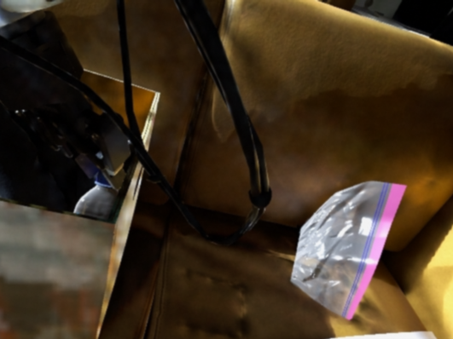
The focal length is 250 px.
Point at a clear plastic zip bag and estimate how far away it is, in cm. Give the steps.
Pixel: (341, 236)
Opposite edges: (316, 301), (360, 184)
Size in pixels = sqrt((360 - 316)^2 + (301 - 184)^2) = 125 px
Physical size ≈ 24.1 cm
Distance = focal length * physical size / size in pixels = 250 * 24.1 / 125 = 48.2 cm
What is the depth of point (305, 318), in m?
0.44
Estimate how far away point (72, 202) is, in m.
0.35
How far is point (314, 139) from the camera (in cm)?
48.1
